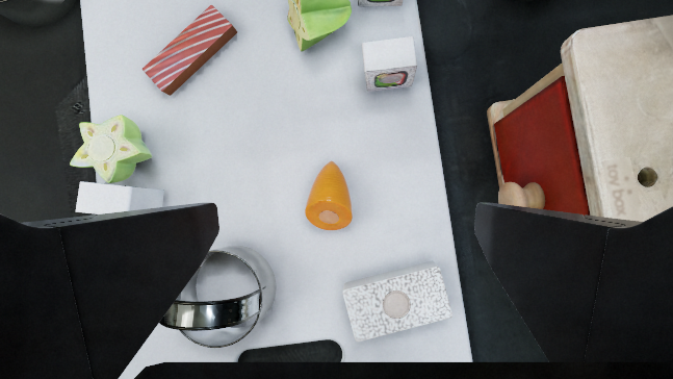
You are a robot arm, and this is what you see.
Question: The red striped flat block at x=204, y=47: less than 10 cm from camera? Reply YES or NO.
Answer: NO

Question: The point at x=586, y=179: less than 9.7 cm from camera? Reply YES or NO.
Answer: NO

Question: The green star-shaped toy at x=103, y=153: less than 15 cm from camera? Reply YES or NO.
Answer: NO

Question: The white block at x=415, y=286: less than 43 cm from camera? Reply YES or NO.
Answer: YES

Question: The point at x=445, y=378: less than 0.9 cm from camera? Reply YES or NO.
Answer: NO

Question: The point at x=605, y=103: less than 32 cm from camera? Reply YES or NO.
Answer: YES

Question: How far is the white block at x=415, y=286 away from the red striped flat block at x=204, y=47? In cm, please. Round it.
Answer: 24

